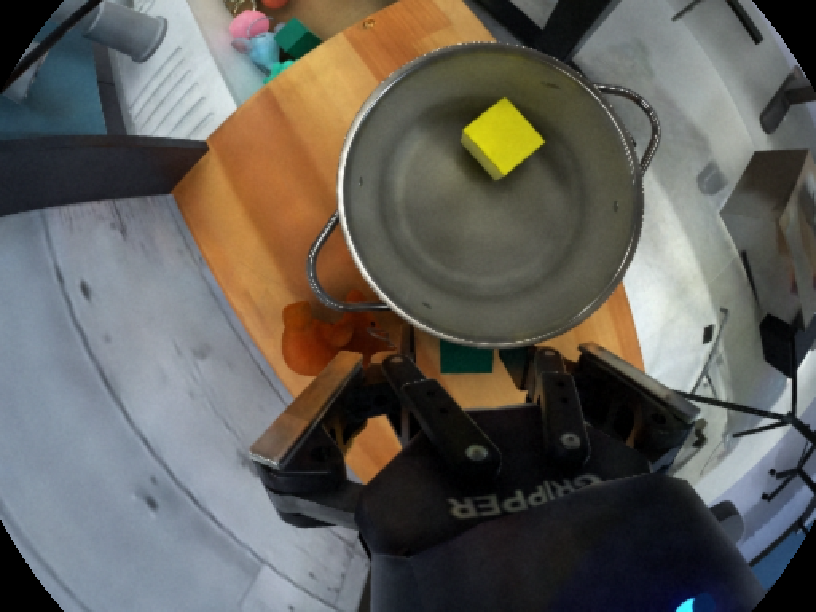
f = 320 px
Operator: What lateral offset do the fingertips have to make up to be aligned with the silver pot @ (410, 155)? Answer in mm. Answer in a sentence.
Robot: I'd say 23 mm left.
Operator: Relative to the gripper's current aim, how far over and up or down is the light blue toy @ (268, 48)? Answer in mm. Tell me briefly.
Robot: Roughly 157 mm left and 234 mm up.
Operator: how far is the hand from point (464, 383) at the finger tips
Answer in mm. Tell me briefly.
Robot: approx 54 mm
Operator: Determine the displacement, expressed in the gripper frame, that brings the fingertips to point (391, 67). Answer in mm. Answer in a sentence.
Robot: Point (391, 67) is 34 mm left, 153 mm up and 40 mm forward.
